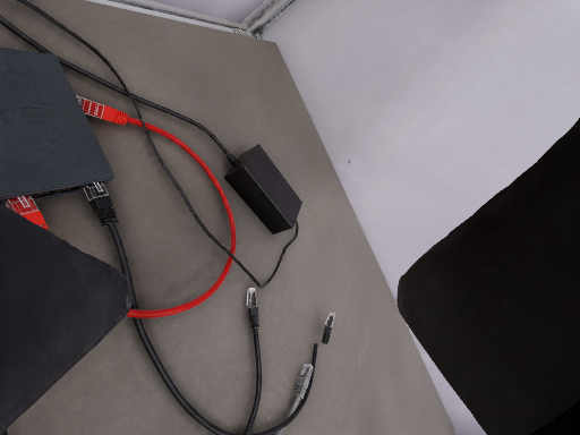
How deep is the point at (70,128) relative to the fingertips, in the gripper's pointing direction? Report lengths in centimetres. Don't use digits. thirteen centimetres
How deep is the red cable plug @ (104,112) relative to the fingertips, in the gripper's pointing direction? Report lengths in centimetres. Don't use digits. eighteen centimetres
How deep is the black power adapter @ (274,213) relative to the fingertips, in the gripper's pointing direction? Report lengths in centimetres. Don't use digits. twenty-nine centimetres
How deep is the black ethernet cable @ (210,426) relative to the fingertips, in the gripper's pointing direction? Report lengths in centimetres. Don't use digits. twelve centimetres
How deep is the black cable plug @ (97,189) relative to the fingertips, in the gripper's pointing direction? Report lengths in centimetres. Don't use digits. thirteen centimetres
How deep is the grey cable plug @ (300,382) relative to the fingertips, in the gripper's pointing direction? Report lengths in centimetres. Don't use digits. twenty-two centimetres
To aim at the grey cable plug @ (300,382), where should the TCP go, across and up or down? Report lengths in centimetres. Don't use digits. two centimetres to the right, twenty-four centimetres down
